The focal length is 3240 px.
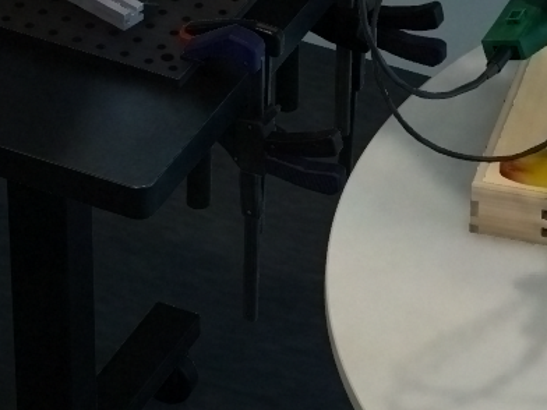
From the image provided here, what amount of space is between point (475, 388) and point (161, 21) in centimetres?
53.0

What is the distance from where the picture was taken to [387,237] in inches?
114.42

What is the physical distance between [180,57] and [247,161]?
0.394ft

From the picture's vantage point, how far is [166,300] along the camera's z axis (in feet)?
13.146

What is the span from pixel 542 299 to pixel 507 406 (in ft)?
0.477

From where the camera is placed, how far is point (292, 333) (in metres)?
3.958

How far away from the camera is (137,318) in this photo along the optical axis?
398.0 cm

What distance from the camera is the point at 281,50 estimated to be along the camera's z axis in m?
2.997

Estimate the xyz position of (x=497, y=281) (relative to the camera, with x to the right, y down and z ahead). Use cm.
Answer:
(19.7, 6.7, 285.8)

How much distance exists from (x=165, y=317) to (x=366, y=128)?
1.961 ft

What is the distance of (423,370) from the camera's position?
2.765 metres

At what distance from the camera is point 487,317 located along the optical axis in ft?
9.250

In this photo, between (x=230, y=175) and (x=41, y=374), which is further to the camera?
(x=230, y=175)

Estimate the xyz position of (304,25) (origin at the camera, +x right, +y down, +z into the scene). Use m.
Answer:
(0.030, -0.173, 3.119)

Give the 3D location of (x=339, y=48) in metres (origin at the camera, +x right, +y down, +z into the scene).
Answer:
(0.066, -0.155, 3.205)

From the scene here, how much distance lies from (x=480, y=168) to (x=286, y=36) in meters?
0.283

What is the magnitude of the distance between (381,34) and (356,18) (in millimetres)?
46

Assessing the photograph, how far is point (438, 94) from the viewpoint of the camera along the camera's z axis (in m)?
2.597

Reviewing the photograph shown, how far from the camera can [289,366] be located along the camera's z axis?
3.912 m
